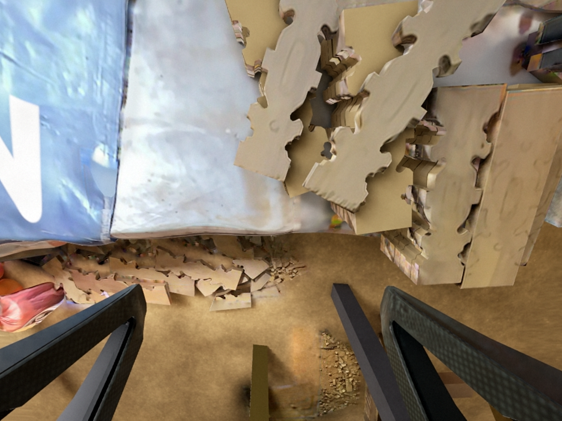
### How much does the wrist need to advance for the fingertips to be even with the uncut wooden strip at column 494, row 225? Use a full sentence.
The axial distance from the jaws to the uncut wooden strip at column 494, row 225 is 0.179 meters.

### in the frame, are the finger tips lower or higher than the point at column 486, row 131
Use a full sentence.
In the frame, the finger tips appear lower than the point at column 486, row 131.

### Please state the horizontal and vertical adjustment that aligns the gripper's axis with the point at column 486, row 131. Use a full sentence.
Aligning the claw with the point at column 486, row 131 in the end effector's frame takes 0.245 meters right and 0.044 meters up.

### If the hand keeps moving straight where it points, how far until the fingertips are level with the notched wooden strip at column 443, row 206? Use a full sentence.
The axial distance from the jaws to the notched wooden strip at column 443, row 206 is 0.181 meters.

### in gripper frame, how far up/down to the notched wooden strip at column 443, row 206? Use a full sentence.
In the gripper's own frame, the vertical correction needed to align with the notched wooden strip at column 443, row 206 is 0.037 meters down.

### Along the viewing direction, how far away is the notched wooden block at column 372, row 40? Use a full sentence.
The distance between the camera and the notched wooden block at column 372, row 40 comes out to 0.219 meters.

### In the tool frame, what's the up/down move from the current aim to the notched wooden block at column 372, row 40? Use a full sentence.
In the wrist view, the vertical jog that puts the tool tip in line with the notched wooden block at column 372, row 40 is 0.125 meters up.

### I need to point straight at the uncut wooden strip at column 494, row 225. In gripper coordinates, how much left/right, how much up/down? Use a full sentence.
To center the uncut wooden strip at column 494, row 225 on the tool axis, the gripper moves 0.275 meters right and 0.060 meters down.

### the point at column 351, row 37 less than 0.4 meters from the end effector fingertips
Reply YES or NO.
YES

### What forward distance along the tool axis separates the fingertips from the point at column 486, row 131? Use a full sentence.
To be level with the point at column 486, row 131, the gripper must still advance 0.202 meters.

